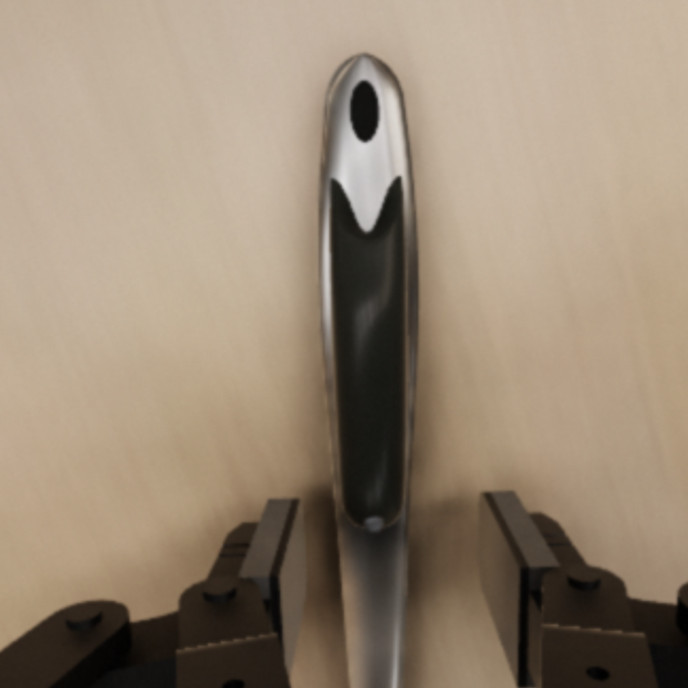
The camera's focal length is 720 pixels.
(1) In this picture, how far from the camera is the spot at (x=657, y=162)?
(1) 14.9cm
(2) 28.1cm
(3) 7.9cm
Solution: 1
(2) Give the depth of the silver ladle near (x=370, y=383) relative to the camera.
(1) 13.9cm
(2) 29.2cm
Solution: 1
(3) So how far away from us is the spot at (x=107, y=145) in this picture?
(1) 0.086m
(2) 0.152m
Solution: 2
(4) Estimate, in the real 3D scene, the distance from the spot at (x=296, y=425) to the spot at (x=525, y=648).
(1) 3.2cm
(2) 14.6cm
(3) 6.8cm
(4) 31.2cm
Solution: 3
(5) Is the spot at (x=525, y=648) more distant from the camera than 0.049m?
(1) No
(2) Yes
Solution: 2
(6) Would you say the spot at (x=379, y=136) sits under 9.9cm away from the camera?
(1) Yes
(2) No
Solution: 2
